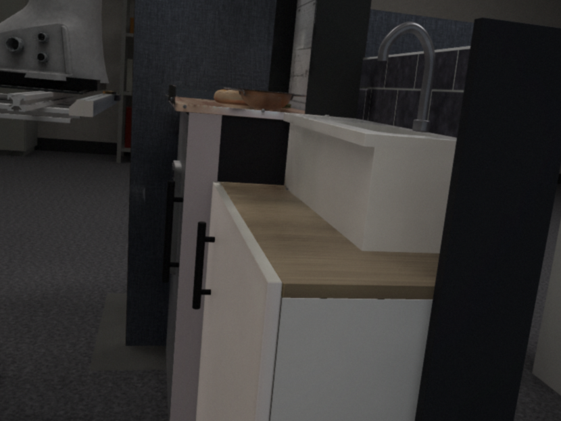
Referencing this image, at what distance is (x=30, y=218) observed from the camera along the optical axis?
244.7cm

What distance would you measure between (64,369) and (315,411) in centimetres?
92.2

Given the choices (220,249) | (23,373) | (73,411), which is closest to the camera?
(220,249)

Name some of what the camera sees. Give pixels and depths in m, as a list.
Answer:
- cupboard door (234, 417): 0.575 m

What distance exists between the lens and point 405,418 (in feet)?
1.639

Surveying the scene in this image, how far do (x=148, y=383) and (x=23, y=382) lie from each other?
251 millimetres

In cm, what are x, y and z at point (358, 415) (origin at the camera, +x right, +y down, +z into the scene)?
(6.7, 17.5, 48.9)

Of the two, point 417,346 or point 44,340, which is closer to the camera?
point 417,346

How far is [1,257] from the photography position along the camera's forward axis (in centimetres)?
192.1

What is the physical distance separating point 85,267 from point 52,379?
2.442 ft

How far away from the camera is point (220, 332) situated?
2.340ft

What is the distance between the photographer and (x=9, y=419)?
1045mm

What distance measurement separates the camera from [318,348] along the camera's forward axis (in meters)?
0.467

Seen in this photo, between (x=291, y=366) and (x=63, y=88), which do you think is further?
(x=63, y=88)

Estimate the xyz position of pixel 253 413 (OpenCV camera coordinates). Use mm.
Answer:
(-23, 170, 479)

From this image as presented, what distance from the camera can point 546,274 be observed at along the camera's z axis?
2.334m

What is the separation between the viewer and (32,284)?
1708 millimetres

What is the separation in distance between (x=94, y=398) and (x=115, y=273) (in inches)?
30.19
